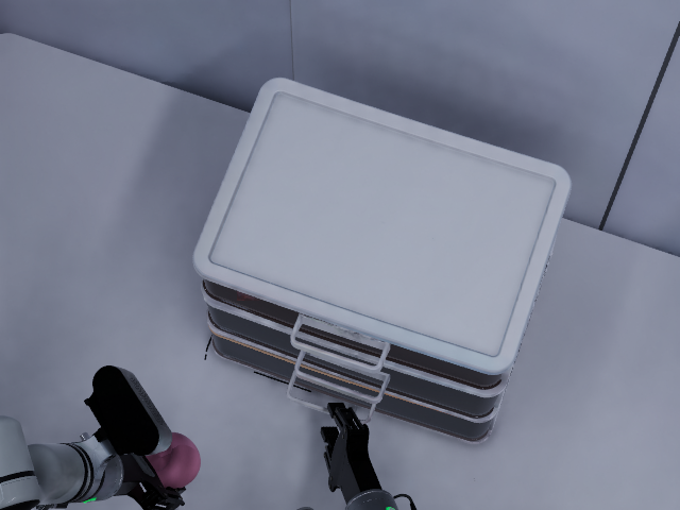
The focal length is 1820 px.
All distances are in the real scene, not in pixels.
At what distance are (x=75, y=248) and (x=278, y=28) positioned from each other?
1.231 feet

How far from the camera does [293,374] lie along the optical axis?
6.703 feet

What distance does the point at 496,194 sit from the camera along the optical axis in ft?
6.163

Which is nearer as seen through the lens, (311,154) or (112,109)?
(311,154)

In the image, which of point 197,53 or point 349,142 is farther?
point 197,53

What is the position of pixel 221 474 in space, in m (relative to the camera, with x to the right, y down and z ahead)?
(-0.135, 0.250, 2.073)

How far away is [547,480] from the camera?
2073mm

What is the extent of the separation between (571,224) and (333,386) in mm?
413

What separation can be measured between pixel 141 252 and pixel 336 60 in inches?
13.34

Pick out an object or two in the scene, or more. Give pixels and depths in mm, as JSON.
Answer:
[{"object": "white drawer cabinet", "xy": [341, 281], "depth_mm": 1846}]

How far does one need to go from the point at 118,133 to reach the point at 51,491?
0.669 m

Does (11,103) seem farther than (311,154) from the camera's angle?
Yes

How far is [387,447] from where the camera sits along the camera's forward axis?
2.085 m

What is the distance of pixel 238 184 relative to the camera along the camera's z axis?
1879 mm

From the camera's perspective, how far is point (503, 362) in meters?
1.811

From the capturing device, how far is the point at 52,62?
88.60 inches

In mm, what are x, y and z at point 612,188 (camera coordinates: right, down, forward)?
(311, -76, 2075)

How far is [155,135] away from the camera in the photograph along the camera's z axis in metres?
2.217
